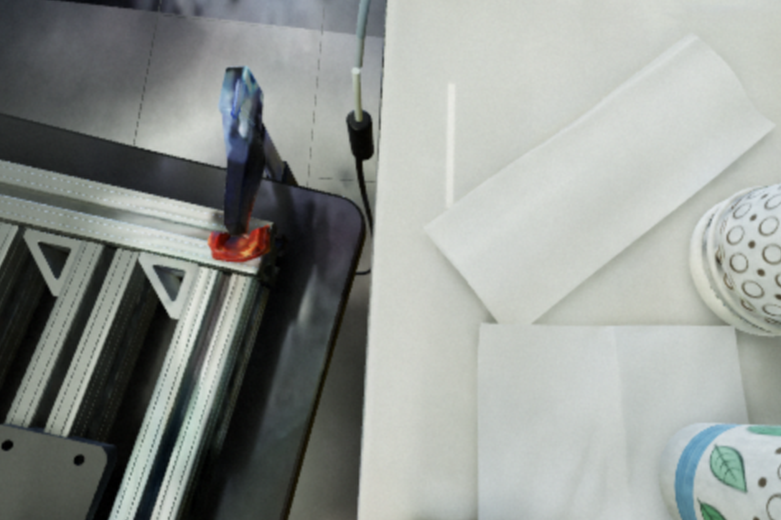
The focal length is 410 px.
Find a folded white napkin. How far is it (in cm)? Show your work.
Pixel: (618, 140)
Edges: (562, 129), (644, 232)
Span in pixels = sqrt((644 - 562)^2 + (232 - 129)^2) = 132 px
Real span: about 8.0 cm
Depth = focal length * real span / span in pixels = 410 * 8.0 / 132 = 24.8 cm
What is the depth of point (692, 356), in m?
0.231
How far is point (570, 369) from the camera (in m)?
0.225
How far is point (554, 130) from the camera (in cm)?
25.6
